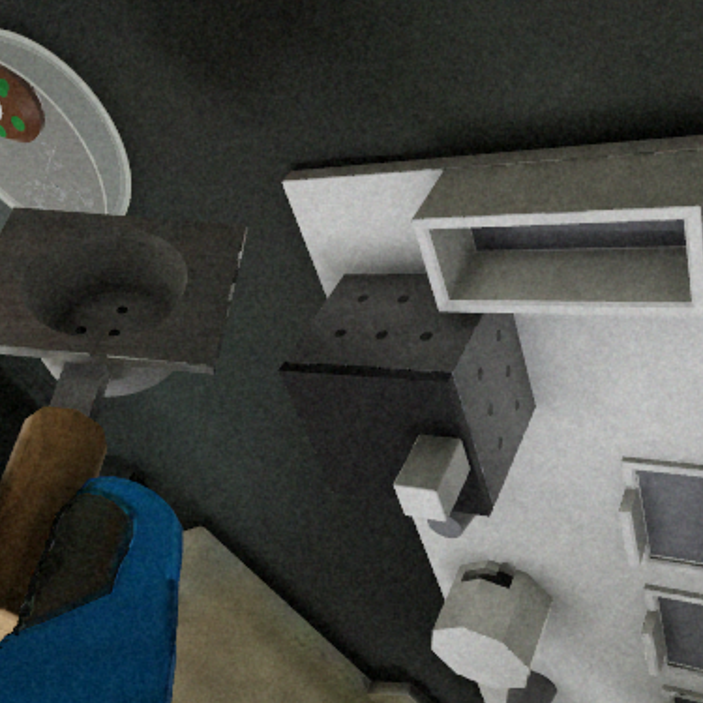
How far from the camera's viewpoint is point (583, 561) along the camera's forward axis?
14.50 inches

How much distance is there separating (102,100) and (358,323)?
12.8 cm

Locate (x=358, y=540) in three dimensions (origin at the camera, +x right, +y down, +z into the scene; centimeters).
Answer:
(0.3, 9.5, 44.9)

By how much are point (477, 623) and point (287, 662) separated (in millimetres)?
181

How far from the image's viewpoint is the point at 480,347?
0.274 m

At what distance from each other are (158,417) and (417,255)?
0.212 meters

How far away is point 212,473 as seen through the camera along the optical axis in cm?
47.3

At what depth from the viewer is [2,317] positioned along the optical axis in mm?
207

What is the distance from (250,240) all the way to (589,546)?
178 millimetres

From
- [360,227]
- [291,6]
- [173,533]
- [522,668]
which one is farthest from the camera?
[522,668]

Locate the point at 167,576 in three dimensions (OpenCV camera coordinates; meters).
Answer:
(-0.028, 0.035, 0.135)

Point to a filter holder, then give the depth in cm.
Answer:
[85, 312], 23.7 cm

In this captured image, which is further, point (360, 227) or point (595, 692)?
point (595, 692)

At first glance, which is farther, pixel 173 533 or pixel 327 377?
pixel 327 377

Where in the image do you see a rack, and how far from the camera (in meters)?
(447, 396), 0.258 meters

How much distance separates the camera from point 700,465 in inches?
12.07

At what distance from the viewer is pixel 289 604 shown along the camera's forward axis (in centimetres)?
54.0

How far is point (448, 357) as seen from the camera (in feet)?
0.861

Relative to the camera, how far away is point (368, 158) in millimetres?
290
